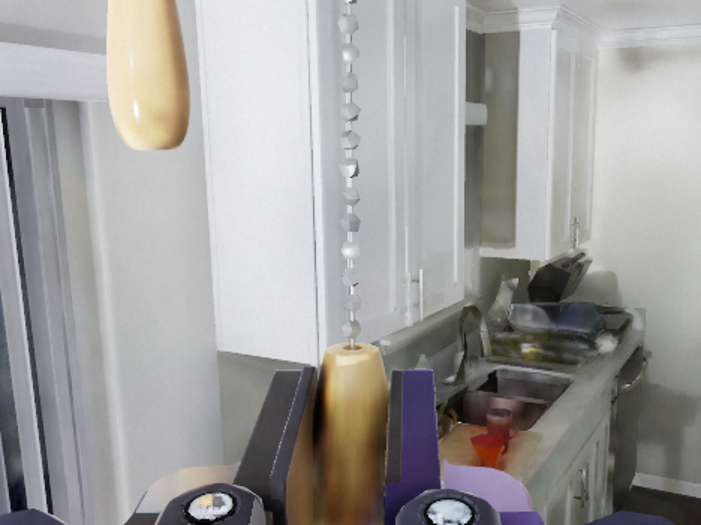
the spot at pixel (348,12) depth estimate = 11.0 cm
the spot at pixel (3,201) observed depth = 142.5 cm
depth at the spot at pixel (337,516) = 11.4 cm
